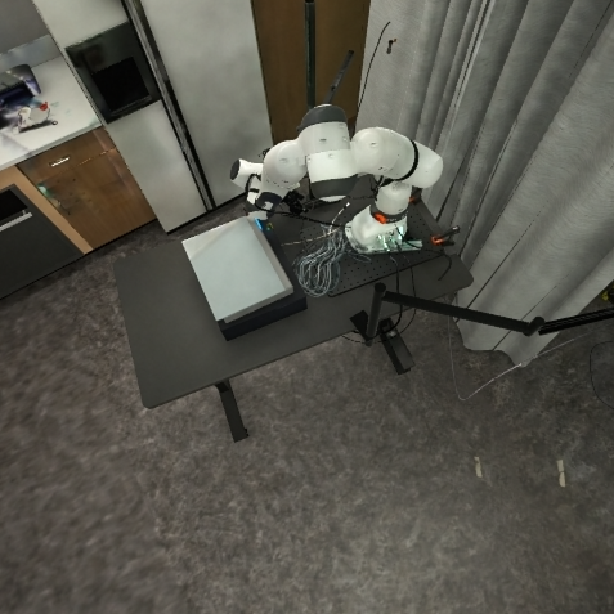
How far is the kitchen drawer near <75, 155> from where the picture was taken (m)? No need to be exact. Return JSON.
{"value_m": 2.2}
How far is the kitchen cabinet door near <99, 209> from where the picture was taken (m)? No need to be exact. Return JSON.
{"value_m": 2.5}
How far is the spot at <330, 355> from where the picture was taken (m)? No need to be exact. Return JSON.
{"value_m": 2.4}
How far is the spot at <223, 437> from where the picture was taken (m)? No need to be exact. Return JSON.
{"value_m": 2.2}
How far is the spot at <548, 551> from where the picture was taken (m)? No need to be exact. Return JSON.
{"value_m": 1.9}
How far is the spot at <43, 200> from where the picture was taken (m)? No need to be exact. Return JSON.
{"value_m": 2.3}
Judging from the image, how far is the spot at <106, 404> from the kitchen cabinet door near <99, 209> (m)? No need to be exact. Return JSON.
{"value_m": 1.2}
